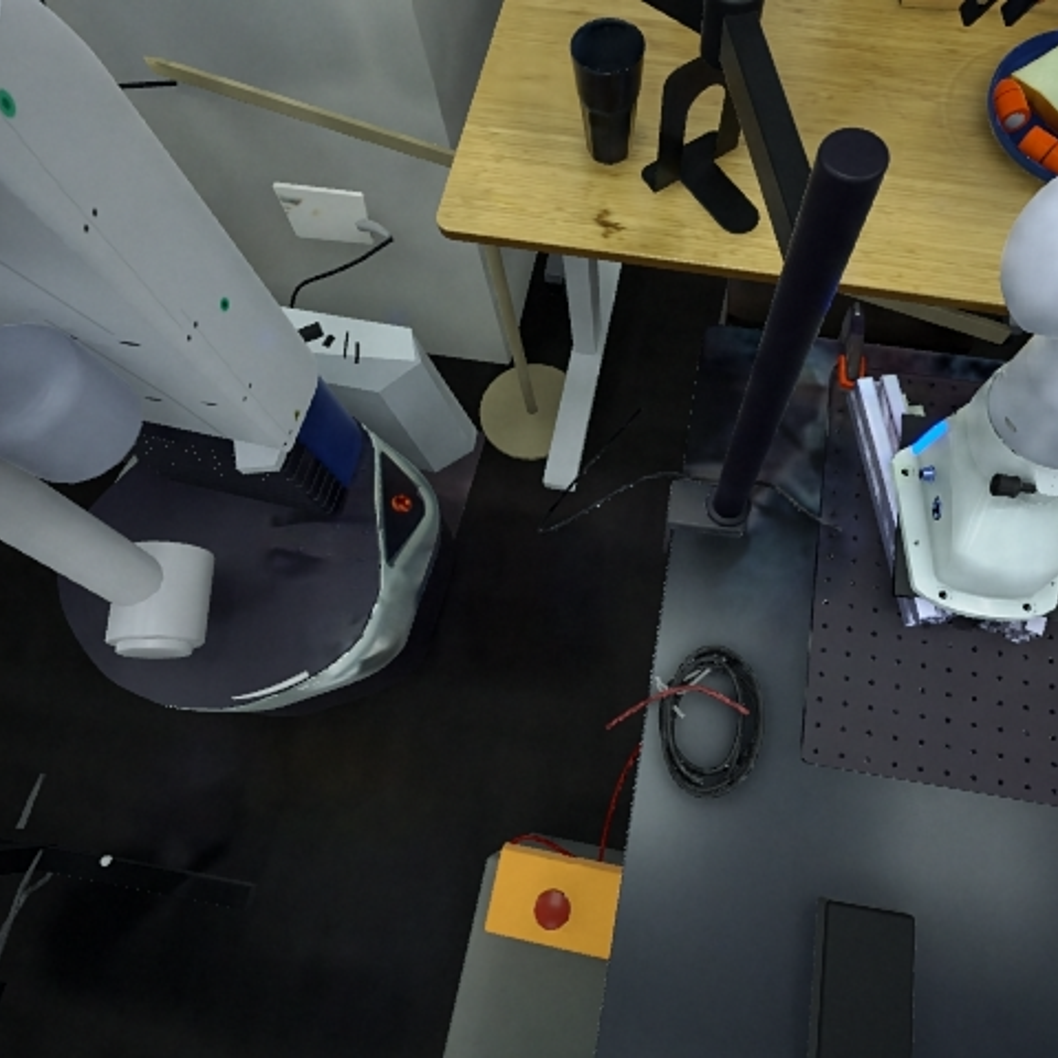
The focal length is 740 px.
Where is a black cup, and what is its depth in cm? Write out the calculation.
Pixel: (600, 95)
Opposite edges: (578, 91), (639, 91)
Apparent size = 639 − 578 = 61 px
True size ≈ 6.4 cm
Distance = focal length × true size ÷ apparent size = 740 × 6.4 ÷ 61 = 77.6 cm
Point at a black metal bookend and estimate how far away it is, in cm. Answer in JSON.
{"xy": [715, 199], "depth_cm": 84.6}
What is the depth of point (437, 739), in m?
1.46
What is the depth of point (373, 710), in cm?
148.3
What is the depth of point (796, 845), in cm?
71.3
